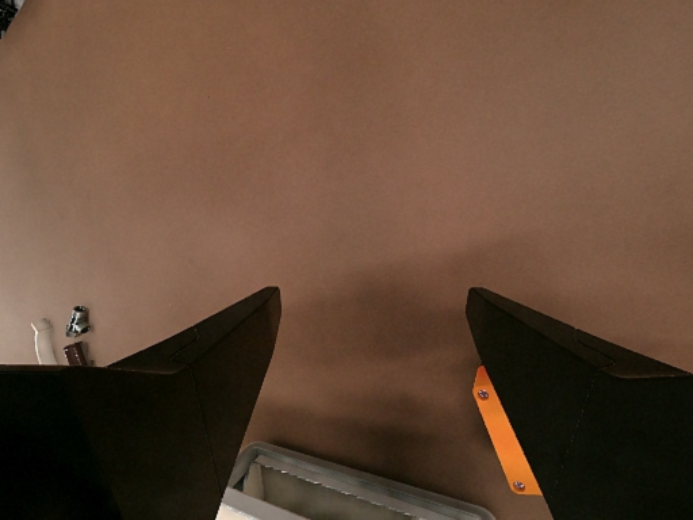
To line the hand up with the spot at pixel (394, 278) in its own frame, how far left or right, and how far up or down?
0.032 metres to the right, 0.078 metres down
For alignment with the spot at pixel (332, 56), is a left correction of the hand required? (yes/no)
yes
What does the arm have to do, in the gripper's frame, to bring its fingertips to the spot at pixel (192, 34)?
0.187 metres to the left, 0.146 metres up, 0.335 metres forward
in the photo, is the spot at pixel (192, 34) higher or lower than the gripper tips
higher
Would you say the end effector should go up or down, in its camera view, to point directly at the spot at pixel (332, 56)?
up
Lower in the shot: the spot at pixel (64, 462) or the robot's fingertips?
the spot at pixel (64, 462)
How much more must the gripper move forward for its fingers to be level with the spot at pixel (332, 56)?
0.246 metres
